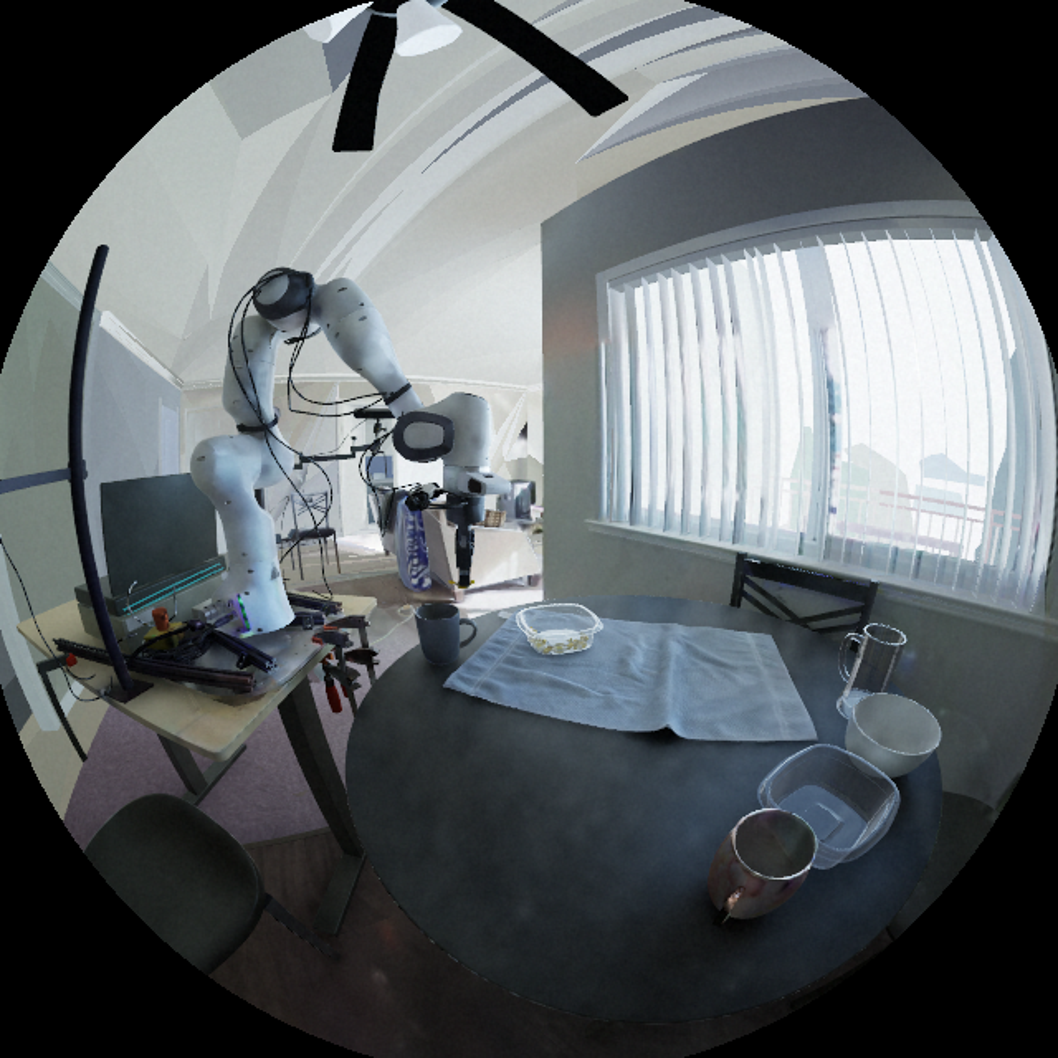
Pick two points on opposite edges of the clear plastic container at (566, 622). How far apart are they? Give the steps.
Physical span ≈ 16.7 cm
Edges: (524, 632), (603, 624)
Span in pixels = √((603 - 524)² + (632 - 624)²) = 79 px
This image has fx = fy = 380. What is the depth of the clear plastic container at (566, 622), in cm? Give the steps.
Depth = focal length · physical span / span in pixels = 380 · 16.7 / 79 = 80.3 cm
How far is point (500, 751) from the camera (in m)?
0.477
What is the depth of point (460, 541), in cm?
67.6
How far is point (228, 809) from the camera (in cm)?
79.2
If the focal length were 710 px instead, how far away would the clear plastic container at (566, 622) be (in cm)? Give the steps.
Depth = focal length · physical span / span in pixels = 710 · 16.7 / 79 = 150.1 cm
